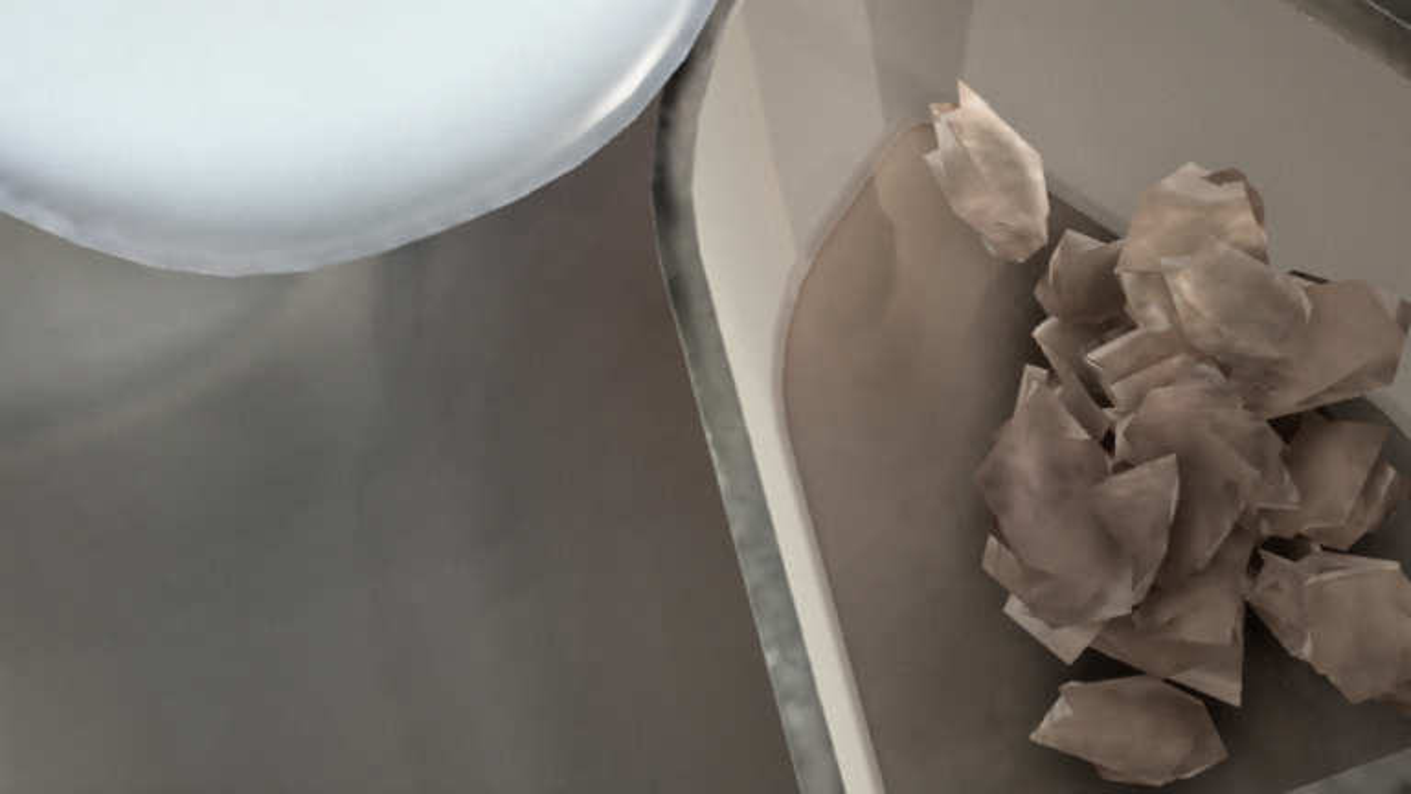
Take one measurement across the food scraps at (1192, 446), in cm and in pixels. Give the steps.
Actual span ≈ 6.9 cm
Endpoints: (1192, 161), (1192, 775)
Span in the image = 775 - 161 = 614 px
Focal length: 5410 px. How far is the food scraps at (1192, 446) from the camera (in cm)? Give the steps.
Depth = focal length × actual span / span in the image = 5410 × 6.9 / 614 = 60.8 cm
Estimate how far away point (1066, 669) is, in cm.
62.4
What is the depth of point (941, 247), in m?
0.64
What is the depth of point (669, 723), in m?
0.62
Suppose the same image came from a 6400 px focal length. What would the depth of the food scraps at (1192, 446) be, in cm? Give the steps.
Depth = focal length × actual span / span in the image = 6400 × 6.9 / 614 = 71.9 cm
